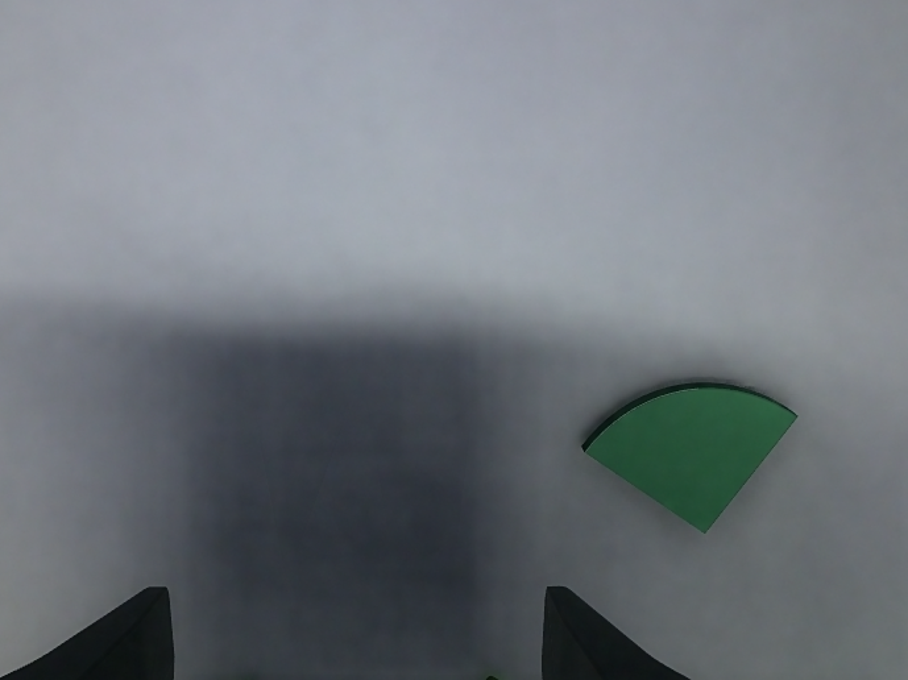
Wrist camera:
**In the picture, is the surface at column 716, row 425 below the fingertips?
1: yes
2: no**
2

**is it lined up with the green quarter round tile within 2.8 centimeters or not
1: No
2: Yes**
1

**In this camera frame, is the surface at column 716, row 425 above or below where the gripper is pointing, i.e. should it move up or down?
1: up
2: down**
1

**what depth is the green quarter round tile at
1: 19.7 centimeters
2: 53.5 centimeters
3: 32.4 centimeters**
1

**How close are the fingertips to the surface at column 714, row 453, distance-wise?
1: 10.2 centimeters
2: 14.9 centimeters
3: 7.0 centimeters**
3

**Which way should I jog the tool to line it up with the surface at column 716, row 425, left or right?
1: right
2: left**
1

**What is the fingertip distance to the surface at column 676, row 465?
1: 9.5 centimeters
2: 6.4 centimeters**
2

